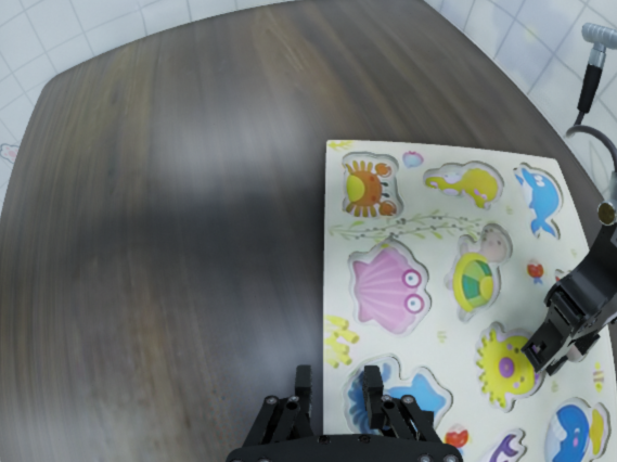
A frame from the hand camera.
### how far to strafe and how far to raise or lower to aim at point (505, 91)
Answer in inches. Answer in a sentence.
That's 7.8 inches right and 7.5 inches up.

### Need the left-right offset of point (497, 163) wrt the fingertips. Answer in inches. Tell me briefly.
Estimate: 5.6 inches right.

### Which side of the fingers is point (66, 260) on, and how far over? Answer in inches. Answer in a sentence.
I'd say 8.5 inches left.

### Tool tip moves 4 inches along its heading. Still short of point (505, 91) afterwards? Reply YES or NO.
YES

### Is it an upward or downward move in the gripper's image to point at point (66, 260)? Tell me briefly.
Should be up.

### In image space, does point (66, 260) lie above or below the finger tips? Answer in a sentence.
In the picture, point (66, 260) is above the finger tips.

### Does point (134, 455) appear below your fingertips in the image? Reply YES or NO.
YES.

